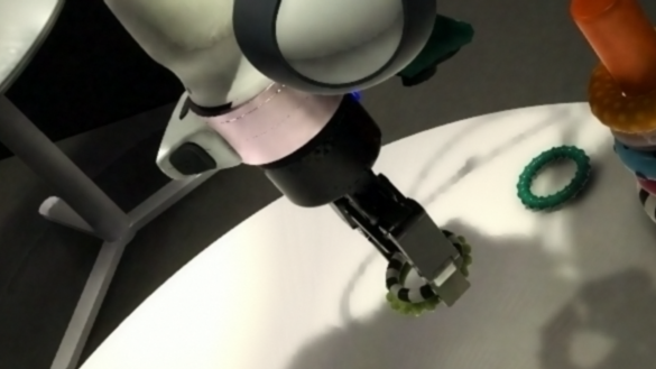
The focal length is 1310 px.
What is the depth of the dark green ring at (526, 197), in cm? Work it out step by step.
Physical size ~ 6.0 cm
Edges: (521, 199), (586, 155)
Apparent size = sqrt((586 - 521)**2 + (199 - 155)**2) = 78 px
Depth = focal length * physical size / apparent size = 1310 * 6.0 / 78 = 100.8 cm
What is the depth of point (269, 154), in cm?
78.3
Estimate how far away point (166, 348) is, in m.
1.220
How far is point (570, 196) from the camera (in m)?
1.017
